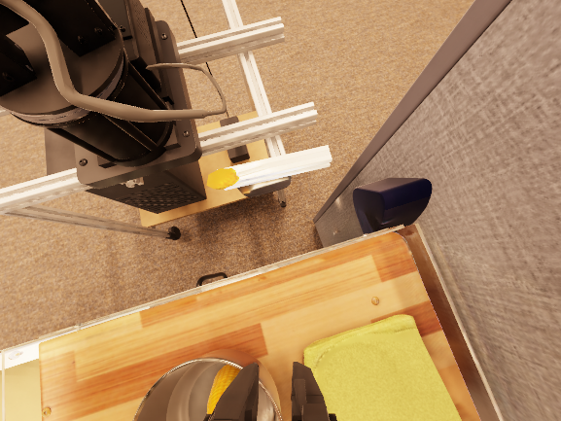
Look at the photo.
What distance separates the surface at (107, 364) from the camera?
Answer: approximately 196 mm
What distance separates the surface at (42, 76) from the camera?
Answer: approximately 151 mm
What distance separates the surface at (226, 374) from the camera?
Answer: approximately 171 mm
What distance separates the surface at (452, 1) from the camera?
Answer: approximately 948 mm
What distance separates the surface at (311, 307) from the camera?
Answer: approximately 192 mm
